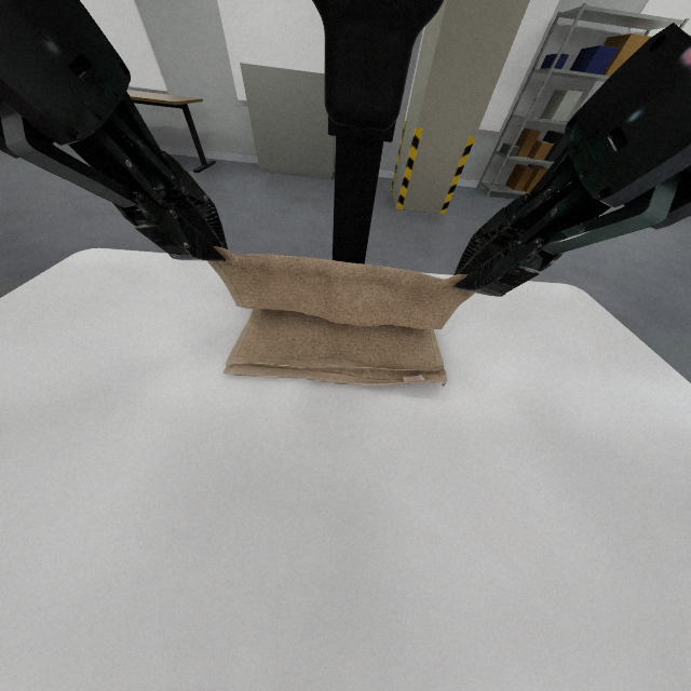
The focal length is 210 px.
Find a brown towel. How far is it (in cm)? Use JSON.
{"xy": [392, 333], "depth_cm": 36.4}
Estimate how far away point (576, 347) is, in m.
0.401
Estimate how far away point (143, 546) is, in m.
0.193
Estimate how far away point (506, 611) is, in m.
0.185
